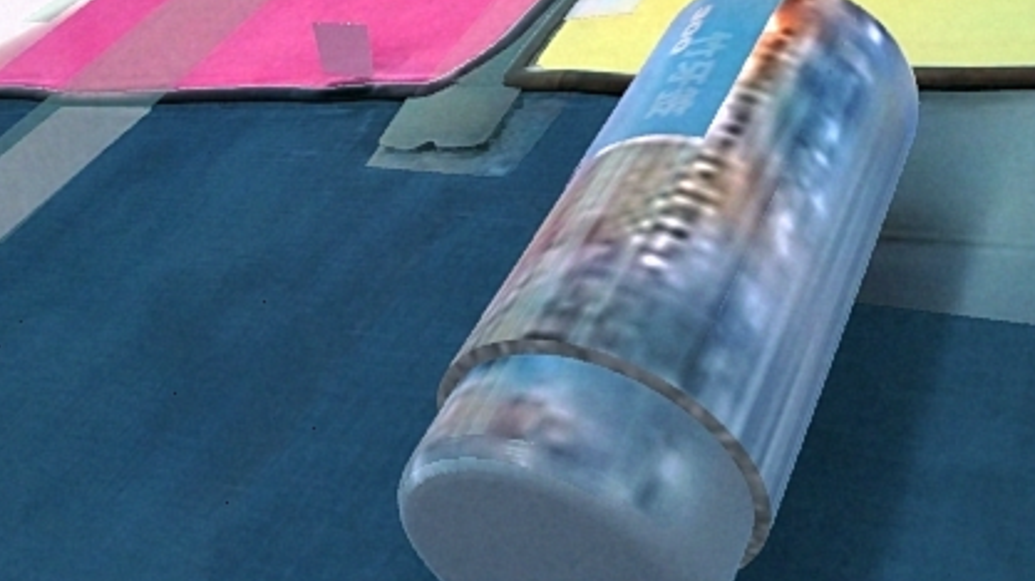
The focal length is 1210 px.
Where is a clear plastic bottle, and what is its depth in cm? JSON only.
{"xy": [708, 261], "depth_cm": 17.0}
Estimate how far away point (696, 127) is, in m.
0.189
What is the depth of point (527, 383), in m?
0.159
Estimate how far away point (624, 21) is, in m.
0.337
